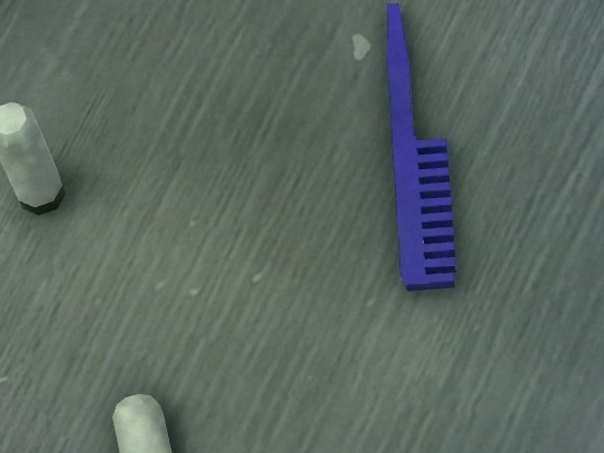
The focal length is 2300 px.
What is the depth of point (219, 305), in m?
0.829
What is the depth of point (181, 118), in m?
0.867
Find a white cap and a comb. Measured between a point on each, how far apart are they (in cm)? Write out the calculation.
White cap: at (135, 413), depth ~ 79.4 cm
Comb: at (413, 160), depth ~ 84.0 cm
Offset in the image plane ~ 13.2 cm
Depth offset = 84.0 - 79.4 = 4.6 cm
Total distance = sqrt(offset in the image plane**2 + depth offset**2) = sqrt(13.2**2 + 4.6**2) = 14.0 cm
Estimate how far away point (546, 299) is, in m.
0.816
